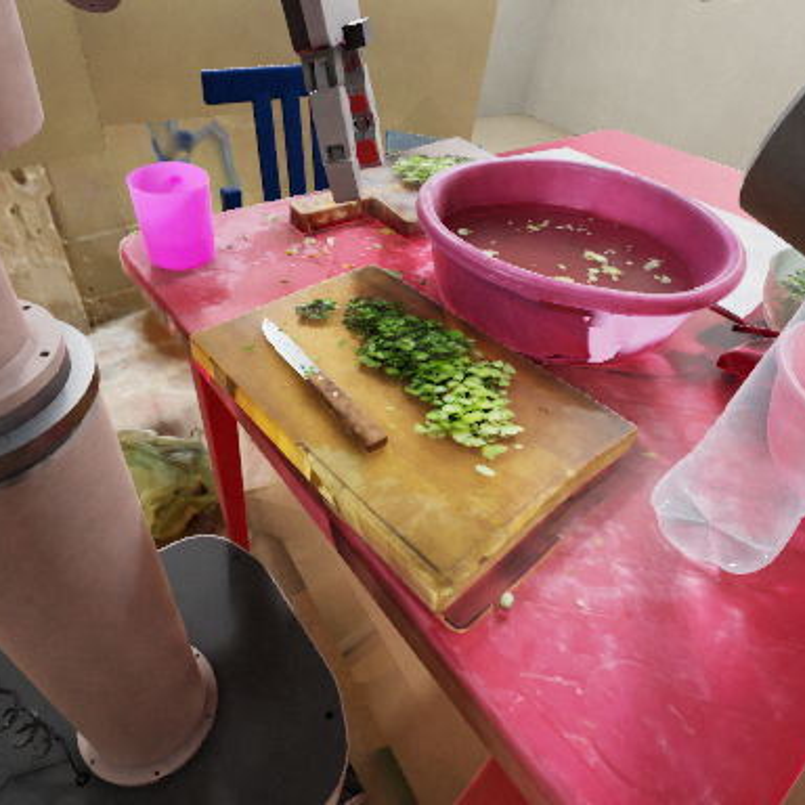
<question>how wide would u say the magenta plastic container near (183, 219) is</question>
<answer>Around 91 millimetres.</answer>
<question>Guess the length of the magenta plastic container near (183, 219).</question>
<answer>Around 136 millimetres.</answer>
